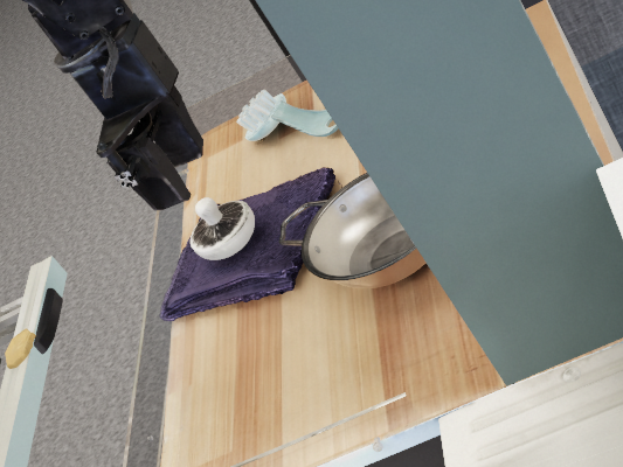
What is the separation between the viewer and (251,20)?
2.675 meters

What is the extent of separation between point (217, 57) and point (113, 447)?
42.76 inches

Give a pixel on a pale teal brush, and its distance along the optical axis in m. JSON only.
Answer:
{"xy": [265, 123], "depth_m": 0.880}

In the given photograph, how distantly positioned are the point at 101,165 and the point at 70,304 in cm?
45.0

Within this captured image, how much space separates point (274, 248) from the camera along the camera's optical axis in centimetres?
76.5

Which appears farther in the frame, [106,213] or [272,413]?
[106,213]

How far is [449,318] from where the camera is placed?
649 millimetres

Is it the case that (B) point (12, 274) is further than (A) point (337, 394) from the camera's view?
Yes

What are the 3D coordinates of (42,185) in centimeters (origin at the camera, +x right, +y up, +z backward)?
(-57.1, 10.3, -260.8)

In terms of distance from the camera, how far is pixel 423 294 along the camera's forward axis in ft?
2.212

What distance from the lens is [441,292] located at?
0.668 m

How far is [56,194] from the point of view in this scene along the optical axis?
2.536 metres

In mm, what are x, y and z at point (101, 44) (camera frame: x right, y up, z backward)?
(-119, 107, -694)

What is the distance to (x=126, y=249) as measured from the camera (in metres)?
2.206

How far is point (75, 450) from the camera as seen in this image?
183.0cm

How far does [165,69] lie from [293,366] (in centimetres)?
18.7

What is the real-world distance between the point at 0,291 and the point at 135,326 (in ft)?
1.516

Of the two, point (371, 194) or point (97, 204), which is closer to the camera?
point (371, 194)
